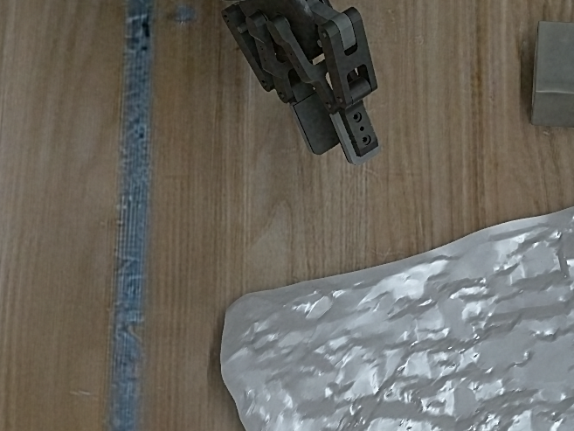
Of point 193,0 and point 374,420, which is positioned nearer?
point 374,420

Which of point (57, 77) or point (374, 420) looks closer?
point (374, 420)

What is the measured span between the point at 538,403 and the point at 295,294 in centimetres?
17.4

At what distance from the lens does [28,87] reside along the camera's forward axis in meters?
1.58

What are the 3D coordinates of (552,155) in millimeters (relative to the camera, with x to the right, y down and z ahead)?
(180, -41, 1545)

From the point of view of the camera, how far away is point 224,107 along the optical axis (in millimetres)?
1572

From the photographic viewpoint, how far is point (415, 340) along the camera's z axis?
1490 mm

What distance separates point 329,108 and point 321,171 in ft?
0.57

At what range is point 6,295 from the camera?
5.002 feet

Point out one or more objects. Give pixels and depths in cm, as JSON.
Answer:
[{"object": "grey block", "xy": [570, 75], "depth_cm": 150.8}, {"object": "aluminum foil", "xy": [503, 396], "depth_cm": 147.2}]

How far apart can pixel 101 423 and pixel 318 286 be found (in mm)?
168

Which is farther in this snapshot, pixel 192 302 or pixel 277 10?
pixel 192 302

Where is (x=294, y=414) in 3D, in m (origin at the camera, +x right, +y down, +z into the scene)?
(0.005, 0.128, 1.458)

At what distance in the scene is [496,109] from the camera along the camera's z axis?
61.43 inches

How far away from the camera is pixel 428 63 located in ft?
5.17

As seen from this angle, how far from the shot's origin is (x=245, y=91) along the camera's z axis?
5.169ft

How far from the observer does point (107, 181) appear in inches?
61.18

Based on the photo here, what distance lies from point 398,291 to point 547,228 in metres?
0.11
